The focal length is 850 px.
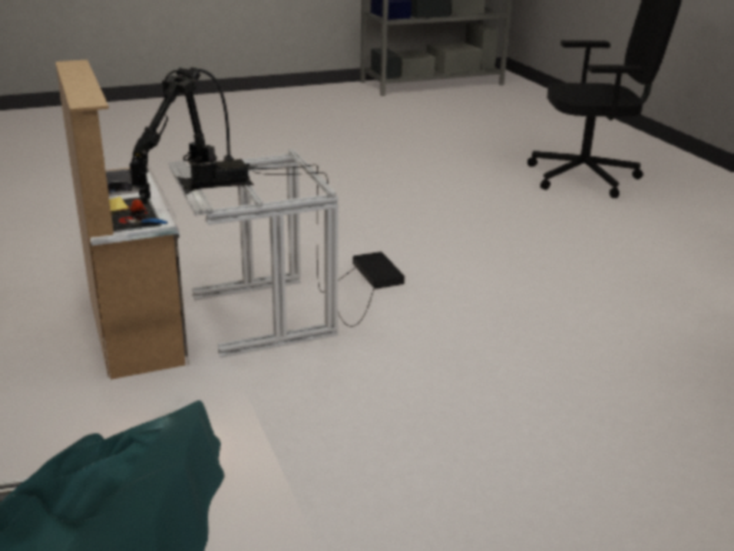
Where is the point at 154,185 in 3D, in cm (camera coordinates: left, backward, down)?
(77.9, -310.5, -32.8)

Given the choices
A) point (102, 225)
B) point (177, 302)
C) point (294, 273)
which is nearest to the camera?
point (102, 225)

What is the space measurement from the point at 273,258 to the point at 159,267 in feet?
1.290

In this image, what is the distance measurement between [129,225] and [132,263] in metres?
0.122

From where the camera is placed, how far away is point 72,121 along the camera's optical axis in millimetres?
2519

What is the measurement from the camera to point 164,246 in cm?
278.4

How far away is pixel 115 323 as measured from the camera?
2.838 metres

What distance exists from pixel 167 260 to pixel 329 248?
1.876 ft

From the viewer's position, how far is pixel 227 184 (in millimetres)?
2979

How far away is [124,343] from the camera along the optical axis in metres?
2.883

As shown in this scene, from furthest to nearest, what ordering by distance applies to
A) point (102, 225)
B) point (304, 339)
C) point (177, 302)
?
point (304, 339), point (177, 302), point (102, 225)

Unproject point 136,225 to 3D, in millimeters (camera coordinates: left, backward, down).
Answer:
(752, -2772, -162)

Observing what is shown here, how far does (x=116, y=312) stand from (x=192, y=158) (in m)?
0.587

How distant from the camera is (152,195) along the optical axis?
301.8cm

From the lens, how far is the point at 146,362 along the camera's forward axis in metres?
2.947

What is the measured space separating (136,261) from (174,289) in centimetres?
16.4

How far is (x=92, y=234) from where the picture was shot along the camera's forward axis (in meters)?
2.691

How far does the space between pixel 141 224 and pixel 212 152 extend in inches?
14.10

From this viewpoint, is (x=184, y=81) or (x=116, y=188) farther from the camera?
(x=116, y=188)

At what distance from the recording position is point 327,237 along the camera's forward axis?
300.9cm

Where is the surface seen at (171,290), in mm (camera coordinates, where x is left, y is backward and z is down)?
(660, -2863, 51)

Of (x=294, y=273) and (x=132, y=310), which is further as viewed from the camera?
(x=294, y=273)

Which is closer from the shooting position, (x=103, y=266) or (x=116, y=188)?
(x=103, y=266)
